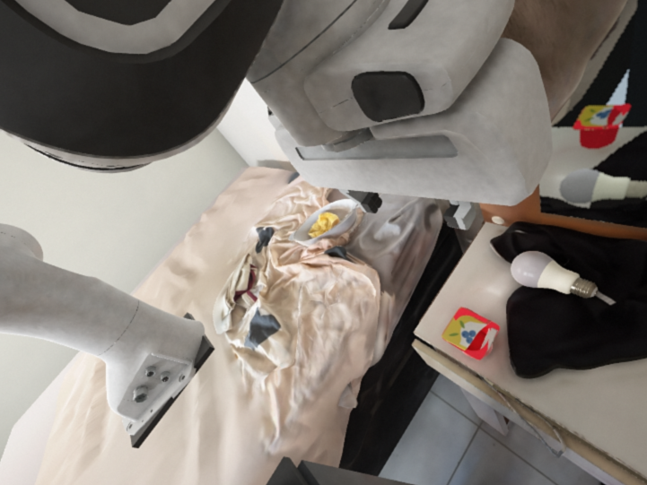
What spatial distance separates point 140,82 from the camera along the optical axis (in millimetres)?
71

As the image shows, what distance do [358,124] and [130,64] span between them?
0.10m

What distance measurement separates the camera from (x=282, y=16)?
11.2 cm

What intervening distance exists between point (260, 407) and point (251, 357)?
0.500 ft

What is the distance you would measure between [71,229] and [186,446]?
1497 millimetres

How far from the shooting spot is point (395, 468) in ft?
3.48

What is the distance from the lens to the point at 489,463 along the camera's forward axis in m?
0.94

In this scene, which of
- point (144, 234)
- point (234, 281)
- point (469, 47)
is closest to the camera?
point (469, 47)

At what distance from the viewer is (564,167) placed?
1.264ft

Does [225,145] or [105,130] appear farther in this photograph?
[225,145]

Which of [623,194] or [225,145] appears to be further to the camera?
[225,145]

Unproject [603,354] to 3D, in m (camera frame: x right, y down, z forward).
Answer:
(0.380, 0.153, 0.381)

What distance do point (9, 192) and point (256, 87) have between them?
6.369ft

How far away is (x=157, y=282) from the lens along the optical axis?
1.33 meters

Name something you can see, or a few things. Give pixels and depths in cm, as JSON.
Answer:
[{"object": "red food container", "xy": [464, 333], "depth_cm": 43.7}, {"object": "light bulb", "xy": [524, 268], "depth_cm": 44.4}]

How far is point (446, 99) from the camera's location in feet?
0.35

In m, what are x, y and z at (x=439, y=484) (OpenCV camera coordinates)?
(0.406, 0.853, 0.967)

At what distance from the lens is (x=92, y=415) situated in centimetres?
94.7
